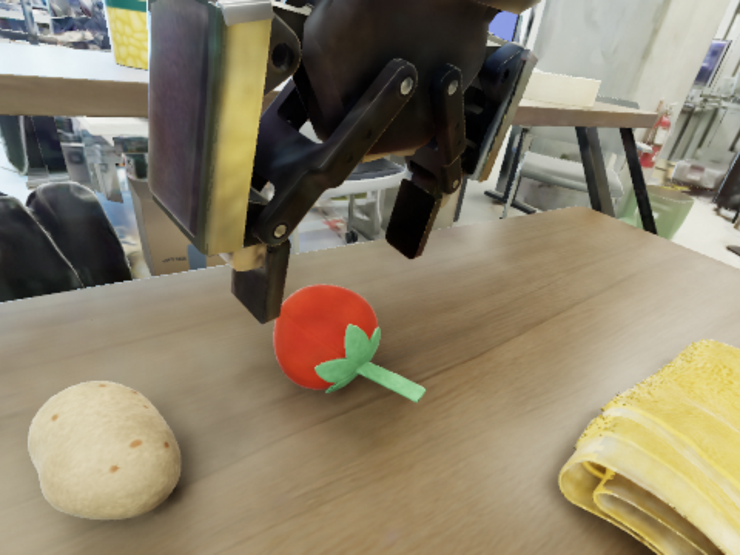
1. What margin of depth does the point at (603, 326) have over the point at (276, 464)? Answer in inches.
About 4.6 inches
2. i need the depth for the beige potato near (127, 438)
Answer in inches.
About 5.7 inches
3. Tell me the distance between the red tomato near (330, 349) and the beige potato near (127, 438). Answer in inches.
About 3.2 inches
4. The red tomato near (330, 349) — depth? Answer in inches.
About 7.5 inches
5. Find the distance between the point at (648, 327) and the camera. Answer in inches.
About 11.8 inches
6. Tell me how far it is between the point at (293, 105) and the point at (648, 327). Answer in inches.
About 11.9 inches
